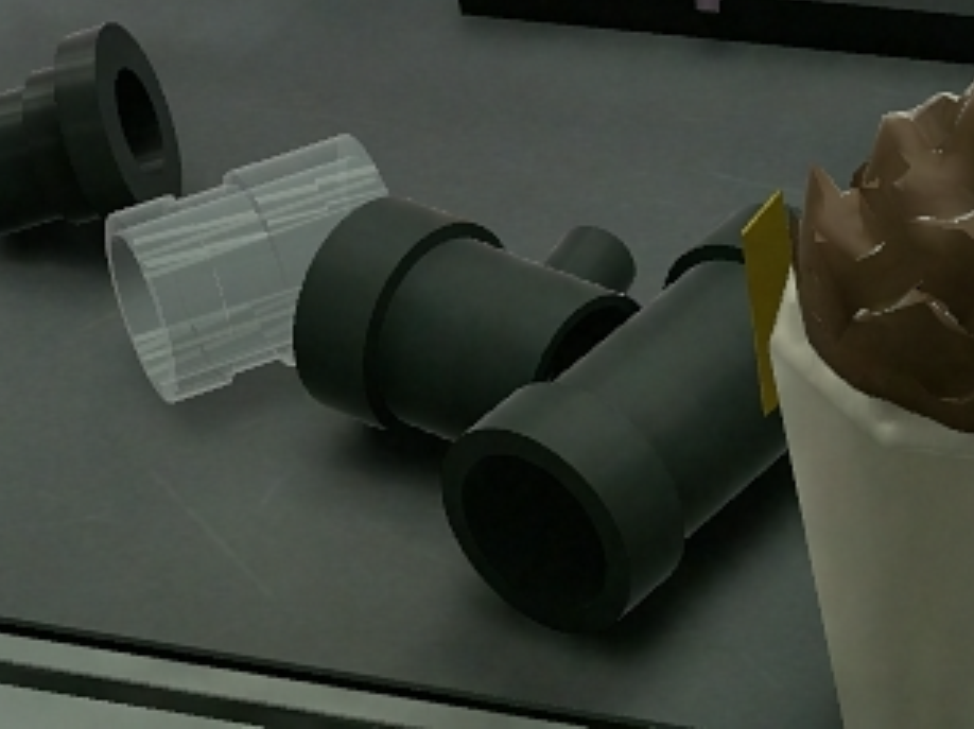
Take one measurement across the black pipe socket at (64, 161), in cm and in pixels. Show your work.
True size ≈ 4.4 cm
Edges: (38, 70), (82, 222)
Size in the image = sqrt((82 - 38)^2 + (222 - 70)^2) = 158 px
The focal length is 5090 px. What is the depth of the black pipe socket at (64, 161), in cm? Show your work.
Depth = focal length * true size / size in the image = 5090 * 4.4 / 158 = 141.7 cm
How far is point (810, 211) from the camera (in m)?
1.121
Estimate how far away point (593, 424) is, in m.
1.209
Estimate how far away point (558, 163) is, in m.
1.418
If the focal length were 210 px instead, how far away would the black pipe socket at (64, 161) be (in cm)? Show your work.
Depth = focal length * true size / size in the image = 210 * 4.4 / 158 = 5.8 cm
